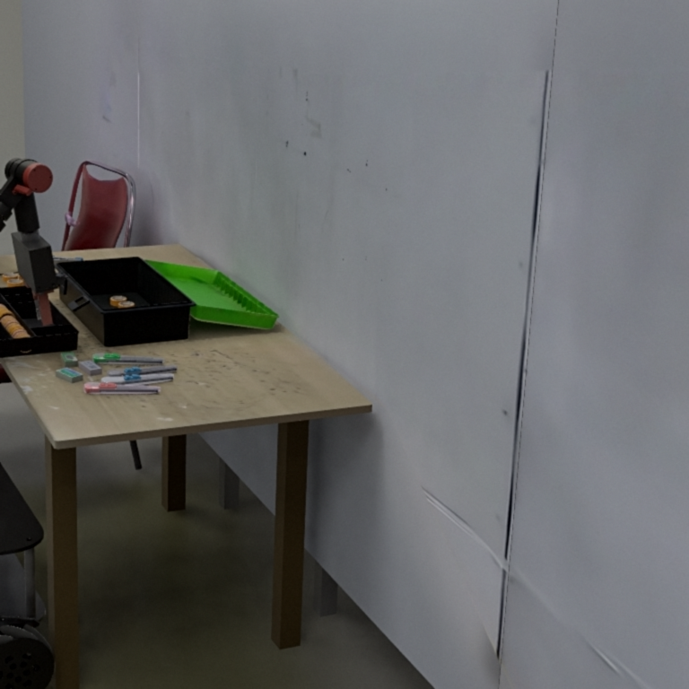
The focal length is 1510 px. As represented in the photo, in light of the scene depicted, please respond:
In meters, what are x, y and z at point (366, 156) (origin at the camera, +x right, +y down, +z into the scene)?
(0.040, -0.346, 2.786)

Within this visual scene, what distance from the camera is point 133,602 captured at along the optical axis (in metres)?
3.40

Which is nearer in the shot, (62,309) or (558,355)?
(558,355)

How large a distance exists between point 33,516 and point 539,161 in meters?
1.39

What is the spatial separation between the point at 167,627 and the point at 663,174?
5.769 feet

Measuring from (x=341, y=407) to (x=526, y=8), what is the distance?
0.87 meters

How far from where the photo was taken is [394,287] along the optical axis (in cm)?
273.2

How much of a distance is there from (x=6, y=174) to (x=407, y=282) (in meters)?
0.80

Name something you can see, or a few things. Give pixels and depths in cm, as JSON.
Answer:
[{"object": "black tool box", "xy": [94, 284], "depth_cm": 337.6}, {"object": "cutter", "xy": [132, 388], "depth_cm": 280.4}, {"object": "red chair", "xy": [98, 204], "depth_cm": 404.5}]

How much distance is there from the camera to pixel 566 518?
227.2 centimetres

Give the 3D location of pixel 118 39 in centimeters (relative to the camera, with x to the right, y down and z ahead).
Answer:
(-61.9, -83.8, 415.4)

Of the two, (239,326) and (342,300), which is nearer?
(342,300)

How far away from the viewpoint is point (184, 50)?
366.3 centimetres

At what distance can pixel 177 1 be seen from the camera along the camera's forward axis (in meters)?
3.68

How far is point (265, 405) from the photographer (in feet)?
9.14

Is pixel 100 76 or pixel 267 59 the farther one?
pixel 100 76

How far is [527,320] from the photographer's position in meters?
2.32

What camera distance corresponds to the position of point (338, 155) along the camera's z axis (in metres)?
2.90
